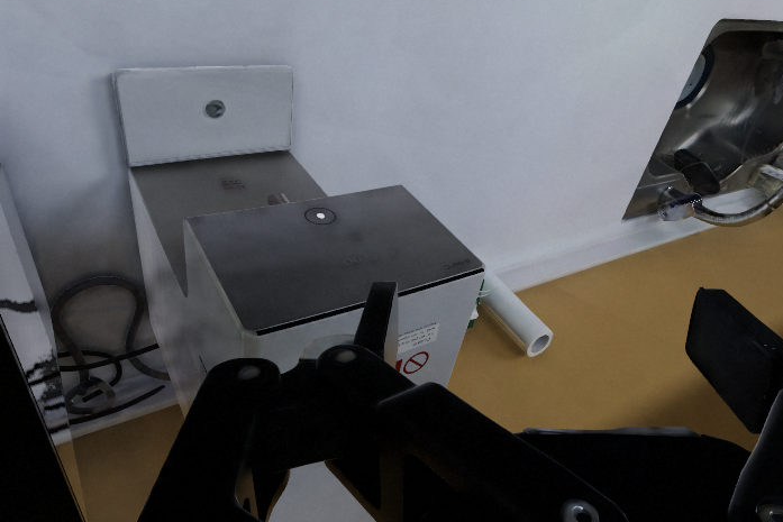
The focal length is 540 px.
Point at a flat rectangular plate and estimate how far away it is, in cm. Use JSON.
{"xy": [175, 127], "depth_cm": 57.1}
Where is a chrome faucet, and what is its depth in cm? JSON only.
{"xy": [681, 204], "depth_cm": 128.2}
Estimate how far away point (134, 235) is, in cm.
64.1
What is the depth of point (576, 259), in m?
1.248
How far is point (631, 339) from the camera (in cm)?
107.8
